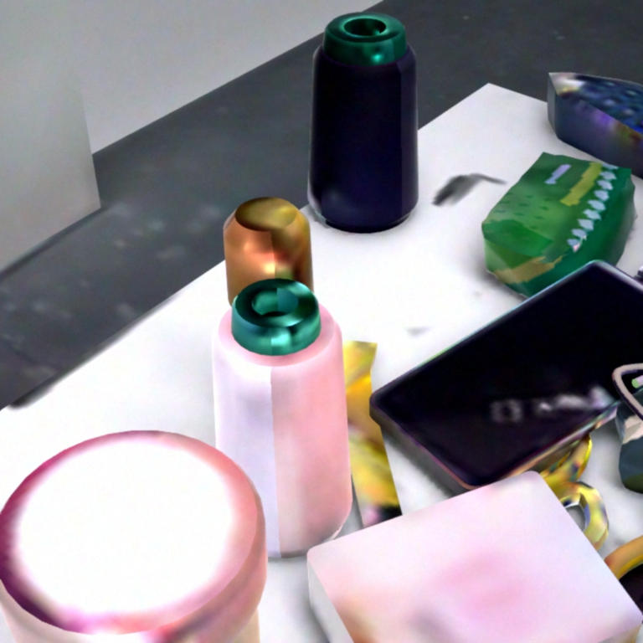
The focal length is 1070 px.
closest between the point at (592, 415) and the point at (130, 542)	The point at (130, 542)
camera-to-dark green-topped cylinder at pixel (351, 57) distance	0.561 meters
the green packet at pixel (588, 199) distance from viewpoint	0.589 meters
depth to the point at (274, 454)	0.401 meters
est. distance the green packet at pixel (588, 199) to the dark green-topped cylinder at pixel (351, 57)	0.152 meters
depth of the point at (258, 290)	0.394 meters
camera-to-point at (74, 550) distance	0.292 meters
line length the point at (281, 358) to the point at (274, 454)	0.041 meters
